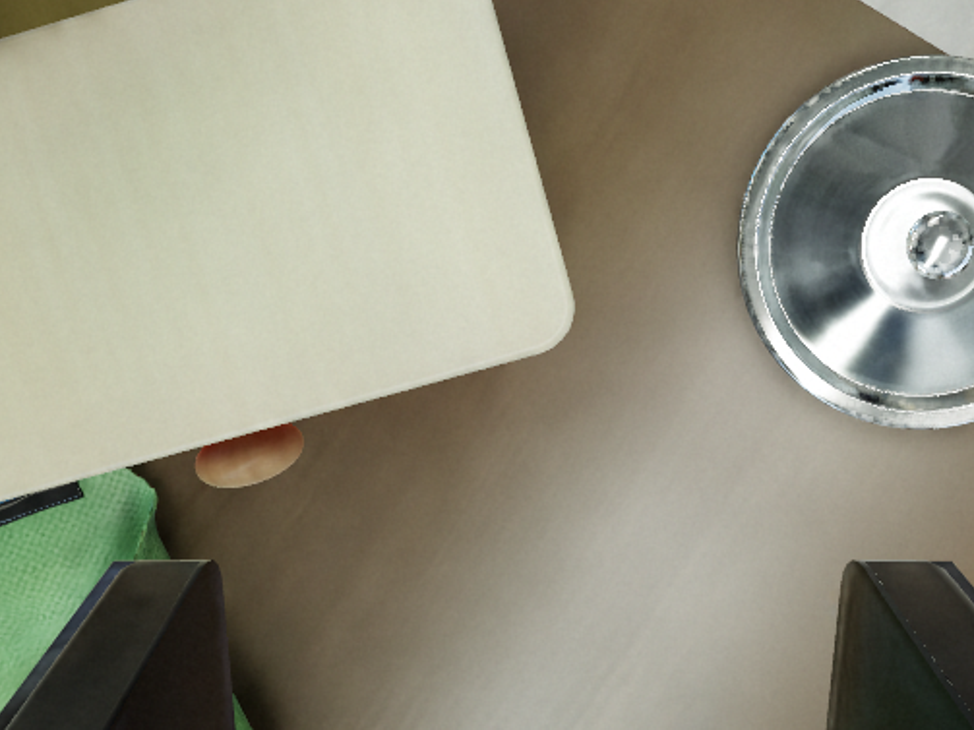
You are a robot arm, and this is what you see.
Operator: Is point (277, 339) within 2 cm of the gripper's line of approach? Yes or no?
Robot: No
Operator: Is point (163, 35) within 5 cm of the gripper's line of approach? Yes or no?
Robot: No
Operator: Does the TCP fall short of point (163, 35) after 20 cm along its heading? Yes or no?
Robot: No
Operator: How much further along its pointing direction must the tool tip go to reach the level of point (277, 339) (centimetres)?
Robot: 7.0
